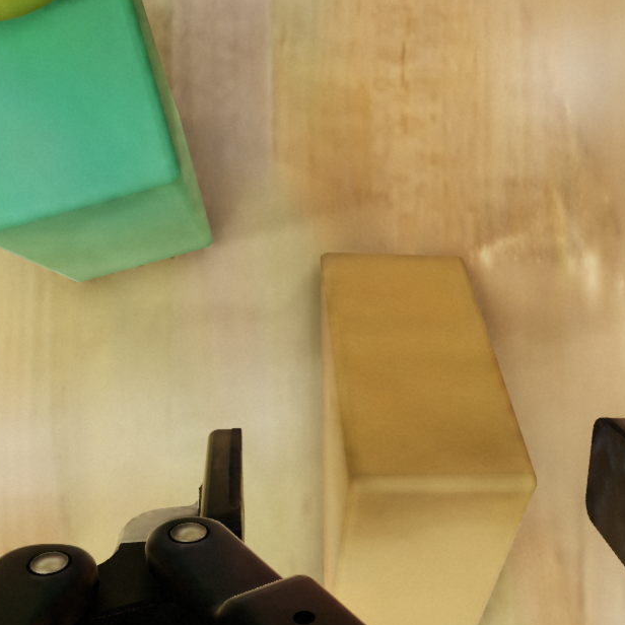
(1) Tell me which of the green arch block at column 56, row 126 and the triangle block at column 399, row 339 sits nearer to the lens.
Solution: The green arch block, by the look of it.
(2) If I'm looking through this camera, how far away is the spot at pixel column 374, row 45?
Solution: Estimated at 21.6 cm.
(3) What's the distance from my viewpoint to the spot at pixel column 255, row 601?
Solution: Roughly 8.9 cm from the viewpoint.
